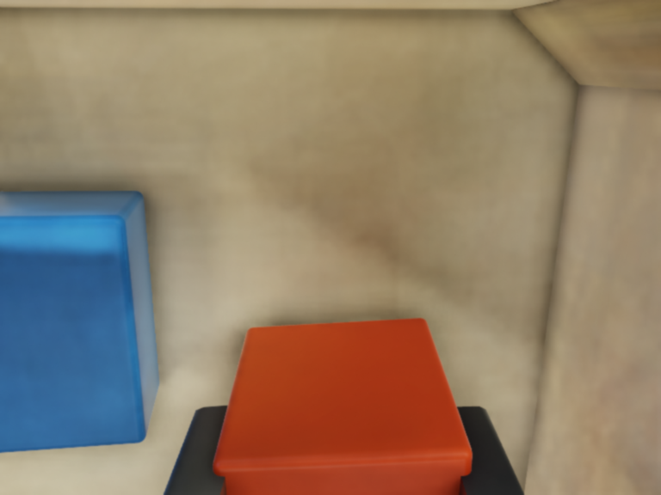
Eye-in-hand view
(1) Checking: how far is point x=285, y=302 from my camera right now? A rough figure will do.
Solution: Looks like 9 centimetres.
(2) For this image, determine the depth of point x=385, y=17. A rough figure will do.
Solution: 8 centimetres.
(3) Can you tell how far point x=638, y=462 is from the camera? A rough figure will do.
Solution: 8 centimetres, roughly.
